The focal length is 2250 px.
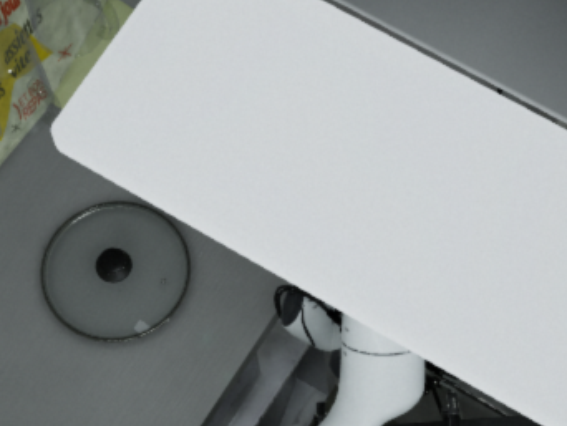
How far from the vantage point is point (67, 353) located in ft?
11.62

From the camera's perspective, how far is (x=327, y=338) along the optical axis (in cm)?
338.0

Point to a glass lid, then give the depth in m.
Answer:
(103, 280), 3.551 m

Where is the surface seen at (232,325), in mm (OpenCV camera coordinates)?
(-80, 178, 3543)

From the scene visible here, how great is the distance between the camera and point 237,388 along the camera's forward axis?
12.546 feet

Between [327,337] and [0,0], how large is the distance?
869mm

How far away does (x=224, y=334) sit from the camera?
3.54 metres

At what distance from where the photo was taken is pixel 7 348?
3.55 meters

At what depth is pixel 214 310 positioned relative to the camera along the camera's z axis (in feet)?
11.66

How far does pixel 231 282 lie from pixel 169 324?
0.388ft

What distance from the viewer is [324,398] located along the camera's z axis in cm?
432.6

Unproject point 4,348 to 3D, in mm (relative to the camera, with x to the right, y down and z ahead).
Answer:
(-441, 215, 3549)

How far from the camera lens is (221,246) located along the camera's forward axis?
3.60 metres
